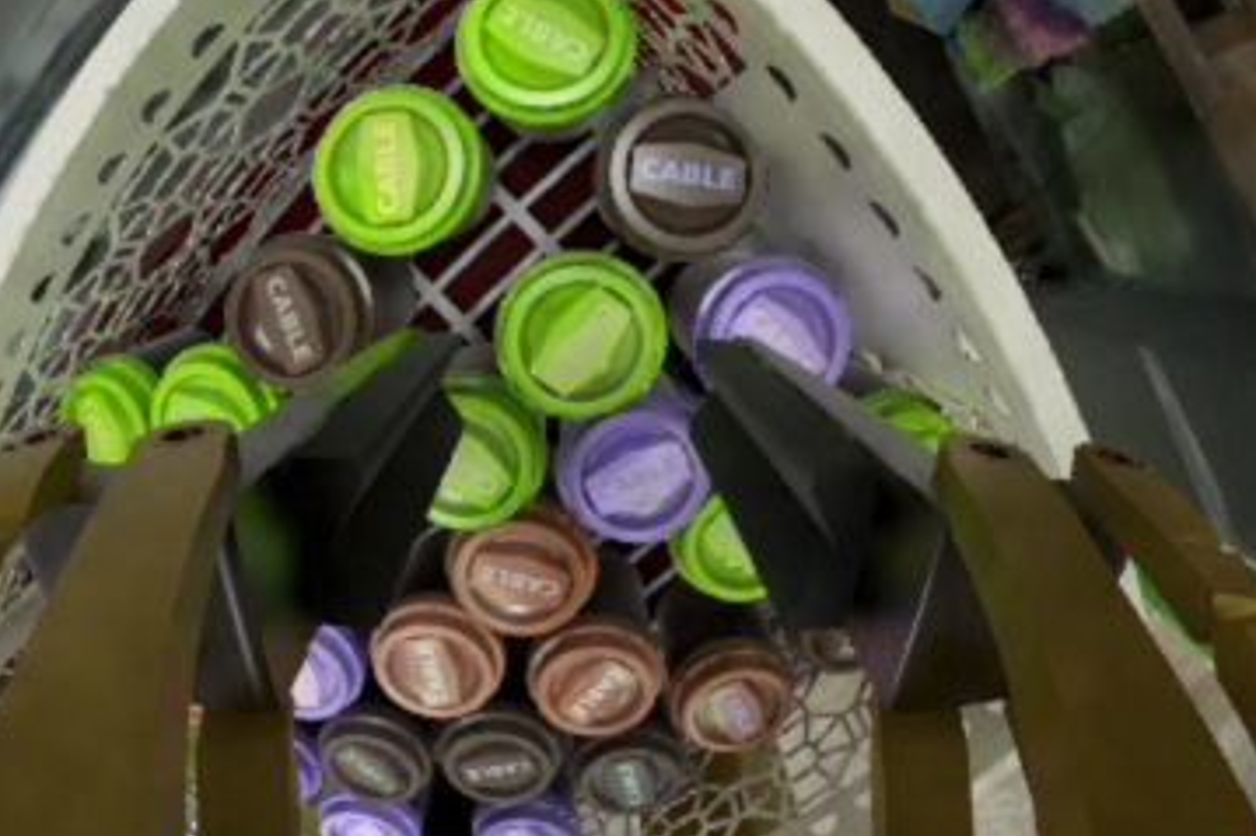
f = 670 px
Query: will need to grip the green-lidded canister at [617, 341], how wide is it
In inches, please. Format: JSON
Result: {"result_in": 2.0}
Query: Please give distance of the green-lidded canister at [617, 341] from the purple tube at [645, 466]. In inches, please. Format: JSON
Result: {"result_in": 1.6}
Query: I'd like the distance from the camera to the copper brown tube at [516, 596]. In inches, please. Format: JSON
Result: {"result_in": 8.6}
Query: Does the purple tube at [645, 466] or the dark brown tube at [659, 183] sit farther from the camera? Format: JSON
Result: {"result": "purple tube"}
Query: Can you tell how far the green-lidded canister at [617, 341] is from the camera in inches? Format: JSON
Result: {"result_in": 7.3}
